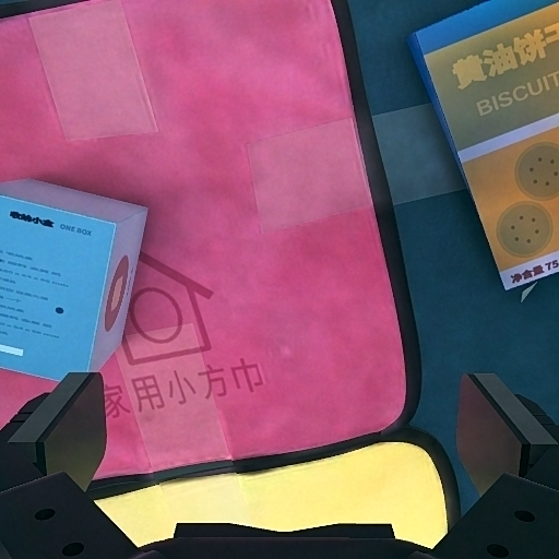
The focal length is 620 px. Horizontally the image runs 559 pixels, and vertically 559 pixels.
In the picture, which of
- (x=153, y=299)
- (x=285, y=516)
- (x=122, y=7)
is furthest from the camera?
(x=285, y=516)

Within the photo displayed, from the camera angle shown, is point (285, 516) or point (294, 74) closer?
point (294, 74)

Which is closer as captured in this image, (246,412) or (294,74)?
(294,74)

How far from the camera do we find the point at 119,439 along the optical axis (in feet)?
1.29

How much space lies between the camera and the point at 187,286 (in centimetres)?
37.2

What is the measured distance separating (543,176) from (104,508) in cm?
33.7

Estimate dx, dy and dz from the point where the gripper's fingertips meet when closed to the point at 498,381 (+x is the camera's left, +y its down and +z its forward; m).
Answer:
(-0.048, -0.007, -0.016)

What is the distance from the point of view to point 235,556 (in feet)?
0.27

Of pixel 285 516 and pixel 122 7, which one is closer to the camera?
pixel 122 7

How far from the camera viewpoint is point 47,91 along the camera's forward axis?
0.35 meters

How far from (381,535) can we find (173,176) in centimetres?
29.7

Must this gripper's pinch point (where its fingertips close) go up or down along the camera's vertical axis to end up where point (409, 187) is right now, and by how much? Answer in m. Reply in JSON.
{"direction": "up", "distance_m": 0.084}

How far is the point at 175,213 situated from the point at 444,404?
206 millimetres

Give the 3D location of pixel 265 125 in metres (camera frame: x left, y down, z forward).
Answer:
(0.008, -0.088, 0.350)

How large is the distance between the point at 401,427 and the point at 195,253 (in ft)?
0.55

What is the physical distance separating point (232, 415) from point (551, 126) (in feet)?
0.82

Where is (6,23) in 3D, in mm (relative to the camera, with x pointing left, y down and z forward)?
(151, -142, 342)

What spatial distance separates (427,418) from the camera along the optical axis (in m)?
0.39

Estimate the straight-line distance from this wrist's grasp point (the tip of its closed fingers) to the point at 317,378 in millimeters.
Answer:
230

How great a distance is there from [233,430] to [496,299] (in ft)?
0.60

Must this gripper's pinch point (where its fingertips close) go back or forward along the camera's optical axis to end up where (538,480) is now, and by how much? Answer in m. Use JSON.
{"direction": "back", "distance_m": 0.058}

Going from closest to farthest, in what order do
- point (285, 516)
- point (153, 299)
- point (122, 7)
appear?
1. point (122, 7)
2. point (153, 299)
3. point (285, 516)

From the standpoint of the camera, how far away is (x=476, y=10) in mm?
320

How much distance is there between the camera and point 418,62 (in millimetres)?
341

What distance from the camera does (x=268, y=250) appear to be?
1.203ft

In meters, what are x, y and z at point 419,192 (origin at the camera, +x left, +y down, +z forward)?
(-0.082, -0.051, 0.363)

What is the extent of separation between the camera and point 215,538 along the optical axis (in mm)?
84
